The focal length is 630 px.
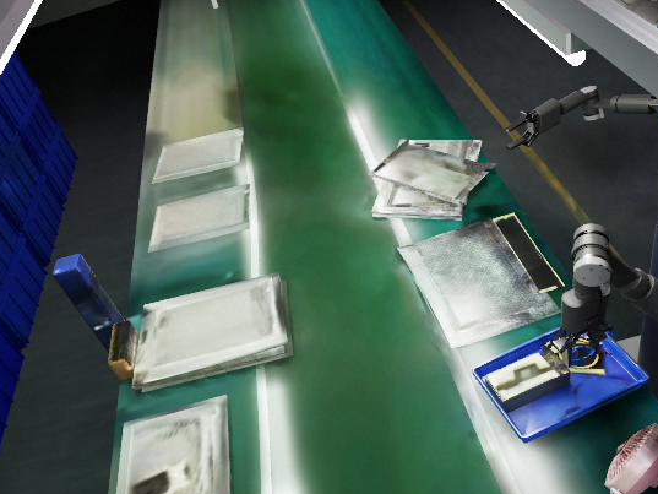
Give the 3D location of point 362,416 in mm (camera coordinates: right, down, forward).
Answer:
(78, 400, 1495)

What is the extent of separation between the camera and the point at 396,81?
8.729ft

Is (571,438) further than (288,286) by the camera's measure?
No

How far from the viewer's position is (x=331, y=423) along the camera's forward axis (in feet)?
4.917

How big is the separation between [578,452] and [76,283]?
1401 millimetres

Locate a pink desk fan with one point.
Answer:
[648, 463]

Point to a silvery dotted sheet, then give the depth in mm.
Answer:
(449,266), 1789 mm

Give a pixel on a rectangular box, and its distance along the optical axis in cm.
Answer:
(542, 392), 139.4 cm

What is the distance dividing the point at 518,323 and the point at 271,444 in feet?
2.226

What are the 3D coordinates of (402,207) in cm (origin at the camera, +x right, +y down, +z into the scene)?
(23.2, -12.4, 199.8)

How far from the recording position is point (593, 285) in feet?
3.520

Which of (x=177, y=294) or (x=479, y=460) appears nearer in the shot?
(x=479, y=460)

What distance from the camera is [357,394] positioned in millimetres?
1544

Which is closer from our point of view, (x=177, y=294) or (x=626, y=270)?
(x=626, y=270)

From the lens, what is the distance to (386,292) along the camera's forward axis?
1773 mm

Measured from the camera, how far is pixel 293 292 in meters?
1.859

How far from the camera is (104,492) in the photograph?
238.0 centimetres

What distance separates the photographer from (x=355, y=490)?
1361 millimetres

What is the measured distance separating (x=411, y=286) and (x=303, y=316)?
31.5 cm

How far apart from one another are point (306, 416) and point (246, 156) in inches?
49.69

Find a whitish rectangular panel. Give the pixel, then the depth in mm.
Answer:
(439, 182), 2038 mm

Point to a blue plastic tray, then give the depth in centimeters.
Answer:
[525, 423], 137.1 centimeters
